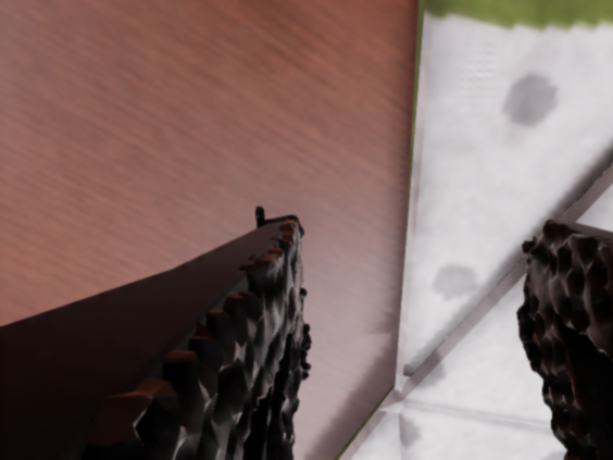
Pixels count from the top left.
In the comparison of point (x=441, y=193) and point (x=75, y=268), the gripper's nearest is point (x=441, y=193).
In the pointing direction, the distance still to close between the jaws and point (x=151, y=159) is 2.7 centimetres.
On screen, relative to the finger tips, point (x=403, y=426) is lower.
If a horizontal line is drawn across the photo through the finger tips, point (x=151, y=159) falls above it.
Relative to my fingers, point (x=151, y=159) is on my left.
